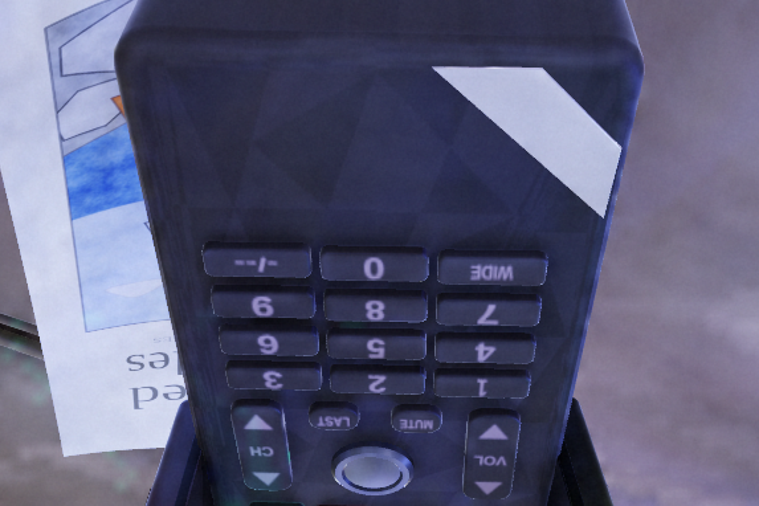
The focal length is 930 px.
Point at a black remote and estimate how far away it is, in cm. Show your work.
Position in the image: (444, 338)
Opposite edges: (152, 237), (607, 237)
Span in pixels = 607 − 152 = 455 px
Actual span ≈ 5.4 cm
Depth = focal length × actual span / span in pixels = 930 × 5.4 / 455 = 11.0 cm
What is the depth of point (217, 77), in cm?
9.6
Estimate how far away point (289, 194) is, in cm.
10.6
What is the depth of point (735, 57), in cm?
21.7
